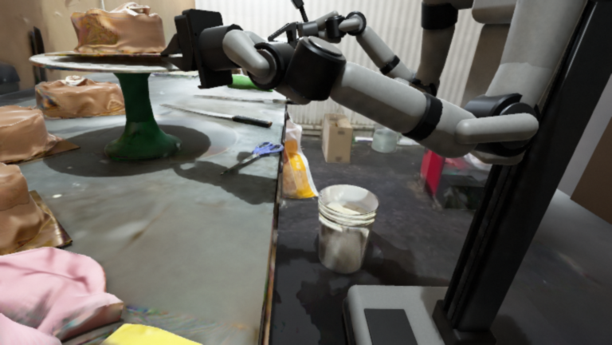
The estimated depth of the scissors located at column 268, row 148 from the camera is 63 cm.
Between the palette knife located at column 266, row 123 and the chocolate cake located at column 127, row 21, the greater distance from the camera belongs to the palette knife.
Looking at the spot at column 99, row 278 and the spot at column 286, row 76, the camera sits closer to the spot at column 99, row 278.
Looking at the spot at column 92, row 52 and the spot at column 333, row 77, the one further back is the spot at column 92, row 52.
